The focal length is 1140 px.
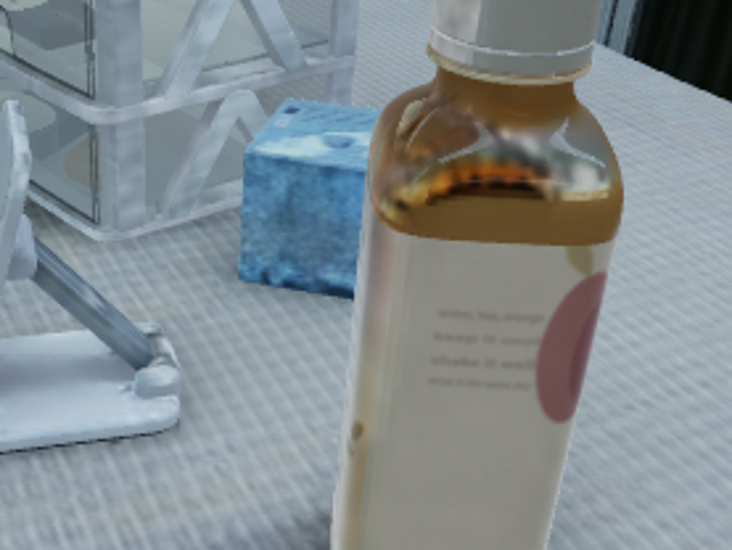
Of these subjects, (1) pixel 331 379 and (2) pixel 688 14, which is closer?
(1) pixel 331 379

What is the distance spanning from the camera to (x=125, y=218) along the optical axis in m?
0.530

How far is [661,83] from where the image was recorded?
2.646ft

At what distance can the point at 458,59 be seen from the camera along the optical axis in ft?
0.873

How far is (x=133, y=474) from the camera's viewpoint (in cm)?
38.6

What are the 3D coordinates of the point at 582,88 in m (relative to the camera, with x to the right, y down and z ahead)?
(0.139, -0.120, 0.772)

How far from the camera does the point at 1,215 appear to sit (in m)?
0.352

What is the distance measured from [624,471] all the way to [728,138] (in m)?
0.356

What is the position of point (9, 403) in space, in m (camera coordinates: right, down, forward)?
(-0.129, 0.046, 0.401)

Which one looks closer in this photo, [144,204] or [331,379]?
[331,379]

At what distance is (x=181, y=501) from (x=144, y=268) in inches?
6.48

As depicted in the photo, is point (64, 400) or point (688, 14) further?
point (688, 14)

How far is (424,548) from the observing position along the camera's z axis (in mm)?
314

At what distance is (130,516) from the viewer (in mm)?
367

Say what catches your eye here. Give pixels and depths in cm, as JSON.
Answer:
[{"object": "drink bottle", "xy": [463, 516], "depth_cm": 30.9}, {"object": "white phone stand", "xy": [83, 384], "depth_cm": 41.6}]

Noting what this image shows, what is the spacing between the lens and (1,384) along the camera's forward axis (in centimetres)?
41.1

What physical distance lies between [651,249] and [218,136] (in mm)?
217

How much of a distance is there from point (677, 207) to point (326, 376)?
10.10 inches
